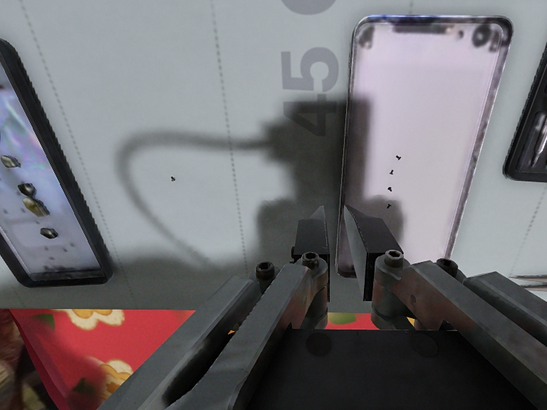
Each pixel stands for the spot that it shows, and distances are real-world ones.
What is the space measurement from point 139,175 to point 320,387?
0.16m

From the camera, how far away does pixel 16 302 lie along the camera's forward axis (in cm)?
23.0

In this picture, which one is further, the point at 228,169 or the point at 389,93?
the point at 228,169

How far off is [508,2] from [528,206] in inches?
4.53

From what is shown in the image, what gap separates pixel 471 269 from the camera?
0.481 ft

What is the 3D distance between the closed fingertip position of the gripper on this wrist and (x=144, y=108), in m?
0.12

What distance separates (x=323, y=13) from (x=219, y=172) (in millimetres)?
103

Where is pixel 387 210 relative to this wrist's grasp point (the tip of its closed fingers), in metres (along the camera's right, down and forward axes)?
(0.039, 0.001, 0.009)

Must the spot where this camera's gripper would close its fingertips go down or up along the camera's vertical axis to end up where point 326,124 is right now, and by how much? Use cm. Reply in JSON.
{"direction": "up", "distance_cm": 4.9}

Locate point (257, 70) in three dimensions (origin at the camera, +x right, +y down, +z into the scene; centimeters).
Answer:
(-0.7, -7.3, 12.7)

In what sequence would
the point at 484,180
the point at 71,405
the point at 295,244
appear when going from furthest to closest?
the point at 71,405
the point at 484,180
the point at 295,244

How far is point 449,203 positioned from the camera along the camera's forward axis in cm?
13.0

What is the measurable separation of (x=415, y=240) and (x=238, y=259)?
0.416ft

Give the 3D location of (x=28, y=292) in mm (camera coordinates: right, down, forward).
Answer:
(-196, 72, 223)

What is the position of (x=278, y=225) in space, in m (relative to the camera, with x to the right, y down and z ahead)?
(0.006, 0.015, 0.160)

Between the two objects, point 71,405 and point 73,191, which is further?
point 71,405

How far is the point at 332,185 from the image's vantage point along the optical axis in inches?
5.61

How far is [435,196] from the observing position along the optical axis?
0.13m

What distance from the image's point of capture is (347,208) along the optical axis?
0.380 feet

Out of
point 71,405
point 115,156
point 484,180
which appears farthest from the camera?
point 71,405

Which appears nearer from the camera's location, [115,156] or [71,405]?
[115,156]

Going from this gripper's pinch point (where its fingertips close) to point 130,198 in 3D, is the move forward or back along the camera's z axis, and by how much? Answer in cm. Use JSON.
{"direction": "forward", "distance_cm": 4.1}

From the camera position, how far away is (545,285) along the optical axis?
0.454ft

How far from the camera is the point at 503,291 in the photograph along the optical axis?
0.04 m

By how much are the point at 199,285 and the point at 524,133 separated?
237 mm

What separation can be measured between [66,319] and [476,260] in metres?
0.64

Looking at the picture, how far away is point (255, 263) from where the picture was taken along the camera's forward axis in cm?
17.5
